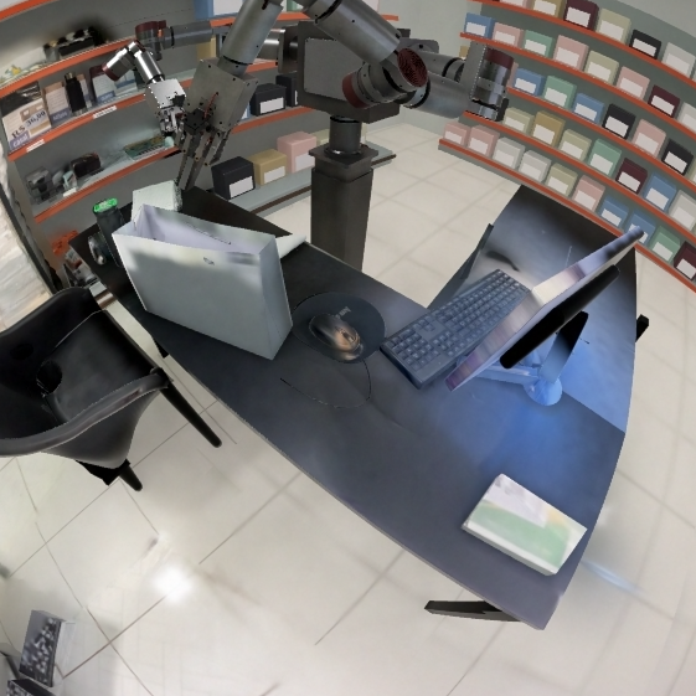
**Is pixel [542, 387] or is the grey paper gift bag at pixel [207, 271] the farther one from the camera?**
pixel [542, 387]

**Find the distance between the black chair at pixel [51, 355] and the computer monitor at pixel [560, 289].**
approximately 144.0 cm

**is the computer keyboard at pixel [444, 329] nearer to camera compared to the black chair at pixel [51, 355]**
yes

